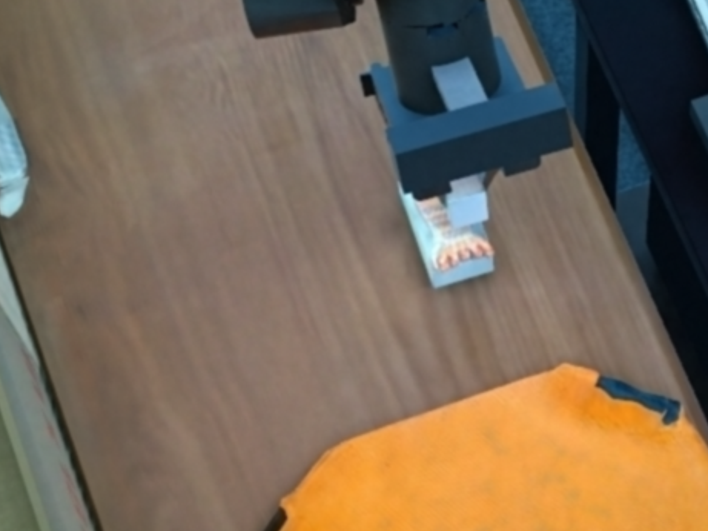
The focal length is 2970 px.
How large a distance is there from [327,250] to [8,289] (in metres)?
0.19

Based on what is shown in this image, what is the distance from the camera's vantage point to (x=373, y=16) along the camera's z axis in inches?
70.93

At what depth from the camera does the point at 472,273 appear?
5.622 feet

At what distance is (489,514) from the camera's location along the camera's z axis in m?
1.65

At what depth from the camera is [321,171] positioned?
1756mm

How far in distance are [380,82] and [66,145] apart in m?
0.25

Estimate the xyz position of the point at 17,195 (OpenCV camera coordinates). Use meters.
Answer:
(-0.198, -0.041, 1.757)

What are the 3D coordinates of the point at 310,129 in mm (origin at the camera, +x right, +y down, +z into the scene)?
(-26, -81, 1769)

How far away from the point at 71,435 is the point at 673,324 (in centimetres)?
82.6

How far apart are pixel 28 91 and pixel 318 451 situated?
29.8 cm

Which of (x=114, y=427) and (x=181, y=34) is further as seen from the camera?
(x=181, y=34)

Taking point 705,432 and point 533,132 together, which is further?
point 705,432

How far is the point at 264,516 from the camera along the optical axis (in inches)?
65.35

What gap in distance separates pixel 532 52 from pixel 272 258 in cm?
20.5

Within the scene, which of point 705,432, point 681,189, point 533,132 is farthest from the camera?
point 681,189

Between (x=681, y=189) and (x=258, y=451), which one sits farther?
(x=681, y=189)

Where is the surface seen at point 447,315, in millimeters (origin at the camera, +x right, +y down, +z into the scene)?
(54, 29, 1709)

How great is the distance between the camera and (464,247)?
1.70 metres

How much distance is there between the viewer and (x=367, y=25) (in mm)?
1799

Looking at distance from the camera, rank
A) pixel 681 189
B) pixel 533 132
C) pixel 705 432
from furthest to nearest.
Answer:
pixel 681 189, pixel 705 432, pixel 533 132

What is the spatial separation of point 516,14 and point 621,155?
2.806 ft

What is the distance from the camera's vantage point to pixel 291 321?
171.3cm

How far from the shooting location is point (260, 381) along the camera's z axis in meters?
1.70
